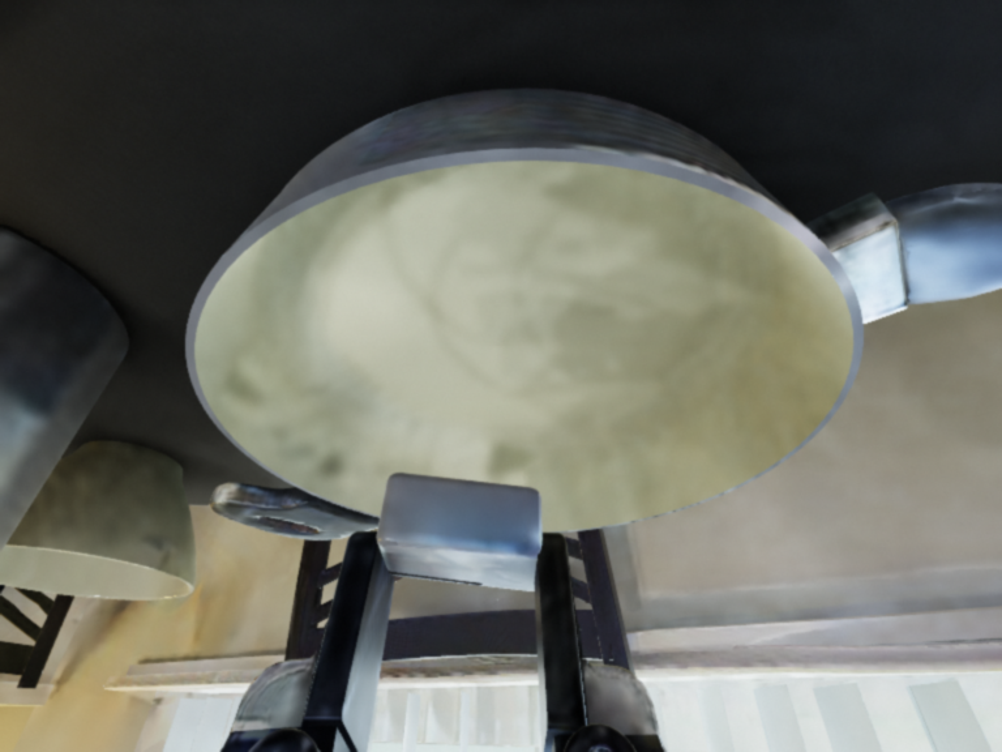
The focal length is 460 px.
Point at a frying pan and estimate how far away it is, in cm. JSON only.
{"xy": [689, 323], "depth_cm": 25.1}
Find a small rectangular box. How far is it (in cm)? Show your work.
Location: (461, 533)
Edges: (379, 522), (542, 540)
Size in the image = sqrt((542 - 379)^2 + (540 - 522)^2) = 164 px
Physical size: about 3.5 cm
Distance = focal length * physical size / size in the image = 460 * 3.5 / 164 = 9.8 cm
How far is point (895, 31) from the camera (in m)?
0.150
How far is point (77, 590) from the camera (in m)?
0.392
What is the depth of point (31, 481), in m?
0.209
